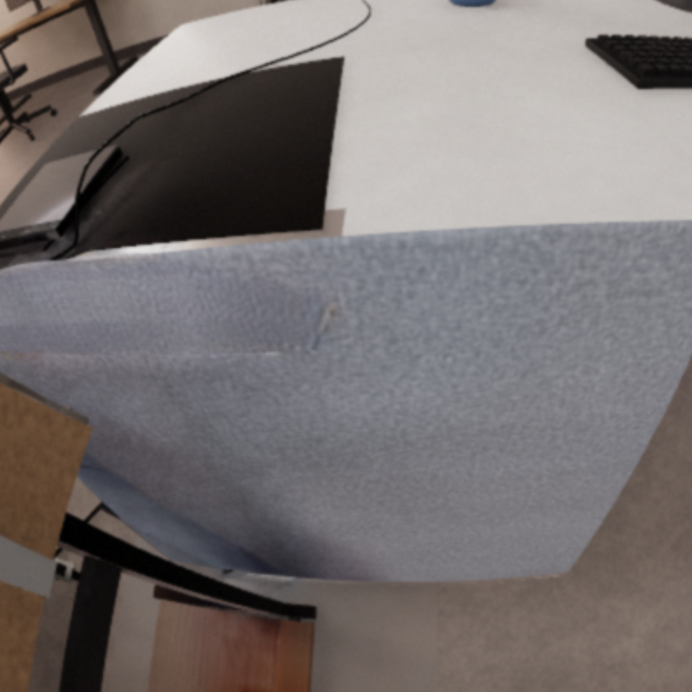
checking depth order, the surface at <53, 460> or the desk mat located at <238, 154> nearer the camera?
Closer: the surface at <53, 460>
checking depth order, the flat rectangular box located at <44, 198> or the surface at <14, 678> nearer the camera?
Closer: the surface at <14, 678>
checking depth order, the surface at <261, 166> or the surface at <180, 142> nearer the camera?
Closer: the surface at <261, 166>
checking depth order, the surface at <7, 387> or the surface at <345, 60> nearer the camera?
Closer: the surface at <7, 387>
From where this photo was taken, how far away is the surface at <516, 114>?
The camera is 0.371 m from the surface at <516, 114>.
